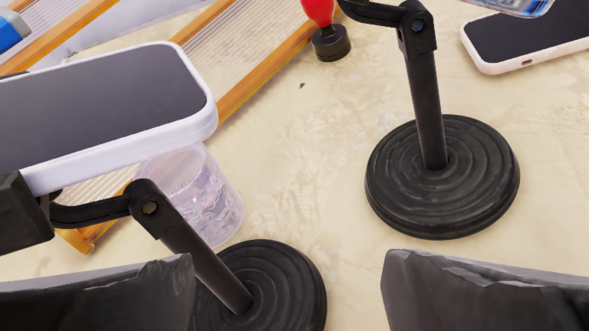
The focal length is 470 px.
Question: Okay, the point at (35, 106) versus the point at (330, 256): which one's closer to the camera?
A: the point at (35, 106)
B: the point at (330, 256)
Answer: A

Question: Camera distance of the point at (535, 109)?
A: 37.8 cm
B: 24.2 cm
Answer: A

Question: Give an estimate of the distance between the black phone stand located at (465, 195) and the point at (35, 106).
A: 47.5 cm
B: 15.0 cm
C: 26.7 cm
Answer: C

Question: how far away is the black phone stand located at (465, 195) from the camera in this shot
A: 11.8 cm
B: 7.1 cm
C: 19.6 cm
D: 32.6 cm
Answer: D

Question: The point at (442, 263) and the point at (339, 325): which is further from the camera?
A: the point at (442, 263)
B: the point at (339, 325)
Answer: B

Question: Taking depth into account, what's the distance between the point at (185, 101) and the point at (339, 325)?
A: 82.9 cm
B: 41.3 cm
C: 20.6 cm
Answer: C

